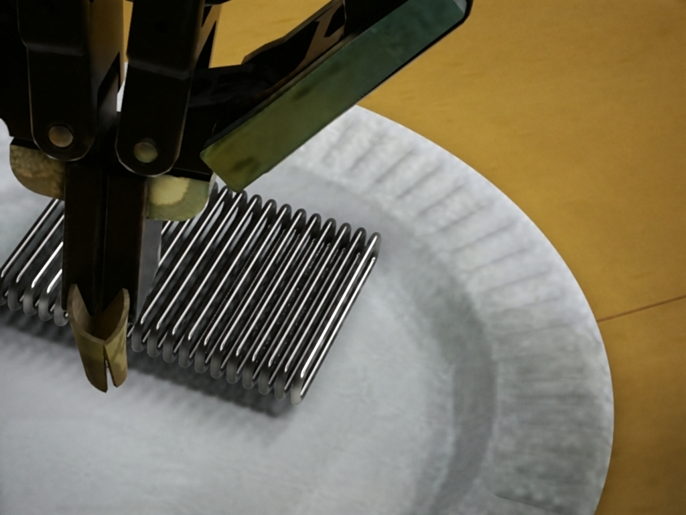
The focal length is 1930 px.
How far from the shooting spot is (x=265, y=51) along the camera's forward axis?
1.224 ft

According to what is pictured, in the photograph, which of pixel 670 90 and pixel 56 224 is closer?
pixel 56 224

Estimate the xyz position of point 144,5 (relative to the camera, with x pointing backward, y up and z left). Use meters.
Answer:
(-0.339, 0.044, 0.035)

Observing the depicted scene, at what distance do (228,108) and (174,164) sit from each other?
1.9 centimetres

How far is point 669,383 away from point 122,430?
0.457ft

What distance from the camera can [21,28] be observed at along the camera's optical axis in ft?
1.136

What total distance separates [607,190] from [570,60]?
0.200 ft

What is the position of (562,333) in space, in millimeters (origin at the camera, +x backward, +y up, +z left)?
(-480, -19, -55)

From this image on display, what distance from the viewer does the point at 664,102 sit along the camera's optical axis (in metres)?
0.578

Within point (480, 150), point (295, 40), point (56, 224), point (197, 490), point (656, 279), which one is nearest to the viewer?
point (295, 40)

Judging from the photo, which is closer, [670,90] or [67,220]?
[67,220]

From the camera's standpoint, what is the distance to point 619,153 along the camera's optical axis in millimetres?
557

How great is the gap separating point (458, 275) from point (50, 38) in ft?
0.583

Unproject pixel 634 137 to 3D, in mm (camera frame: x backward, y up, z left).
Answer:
(-564, 35, -85)

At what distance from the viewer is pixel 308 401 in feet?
1.544

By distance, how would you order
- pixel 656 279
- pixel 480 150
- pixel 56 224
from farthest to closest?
pixel 480 150, pixel 656 279, pixel 56 224

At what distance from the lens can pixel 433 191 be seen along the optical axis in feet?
1.698

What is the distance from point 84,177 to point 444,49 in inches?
9.27

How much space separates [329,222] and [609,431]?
9.2 centimetres

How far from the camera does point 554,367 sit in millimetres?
472

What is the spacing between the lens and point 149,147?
1.185 feet

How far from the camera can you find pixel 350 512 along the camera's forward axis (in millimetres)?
446
